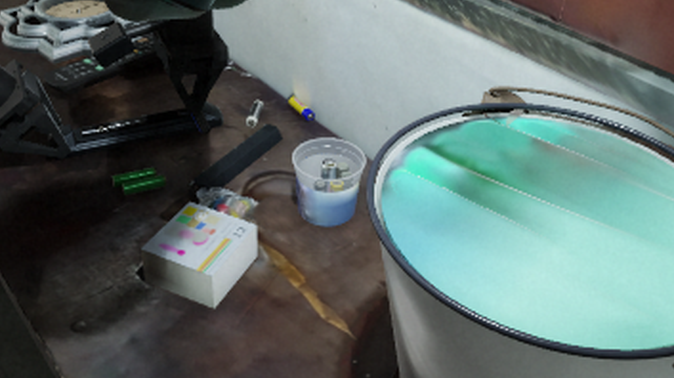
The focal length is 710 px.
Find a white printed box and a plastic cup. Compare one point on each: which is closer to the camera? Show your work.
White printed box: at (201, 249), depth ≈ 69.4 cm
Plastic cup: at (337, 197), depth ≈ 77.5 cm
Comparison: 69.4 < 77.5
Answer: white printed box
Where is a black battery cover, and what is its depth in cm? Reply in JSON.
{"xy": [233, 163], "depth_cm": 87.0}
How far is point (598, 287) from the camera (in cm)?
41.4
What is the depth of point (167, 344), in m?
0.649
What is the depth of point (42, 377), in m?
1.500
